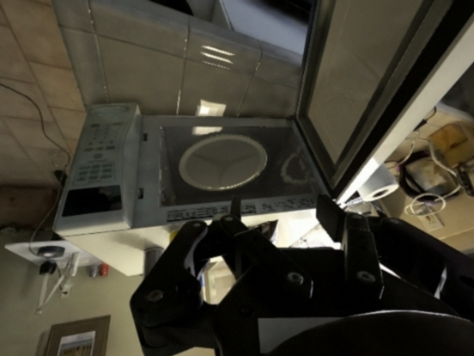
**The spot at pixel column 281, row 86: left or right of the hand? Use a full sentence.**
The spot at pixel column 281, row 86 lies to the gripper's right.

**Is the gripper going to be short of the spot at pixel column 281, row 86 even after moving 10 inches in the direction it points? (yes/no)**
yes

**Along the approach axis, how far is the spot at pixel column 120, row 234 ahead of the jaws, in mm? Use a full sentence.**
Projected onto the approach axis, the distance from the fingertips to the spot at pixel column 120, row 234 comes to 140 millimeters.

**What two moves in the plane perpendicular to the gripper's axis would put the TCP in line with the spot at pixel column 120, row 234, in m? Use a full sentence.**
The sideways and vertical offset from the gripper's axis to the spot at pixel column 120, row 234 is 0.239 meters to the left and 0.123 meters down.

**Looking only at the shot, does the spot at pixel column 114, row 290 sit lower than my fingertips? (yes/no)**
Yes.

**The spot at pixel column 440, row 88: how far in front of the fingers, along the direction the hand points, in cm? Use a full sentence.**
In the pointing direction, the distance still to close between the jaws and the spot at pixel column 440, row 88 is 6.8 centimeters.

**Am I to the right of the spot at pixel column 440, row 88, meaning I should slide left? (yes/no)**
no

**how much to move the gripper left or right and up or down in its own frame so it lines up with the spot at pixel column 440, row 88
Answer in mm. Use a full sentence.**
The in-plane displacement from the gripper axis to the spot at pixel column 440, row 88 amounts to 172 millimeters to the right and 96 millimeters up.

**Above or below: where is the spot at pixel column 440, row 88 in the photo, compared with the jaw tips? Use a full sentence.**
The spot at pixel column 440, row 88 appears above the jaw tips in the photo.

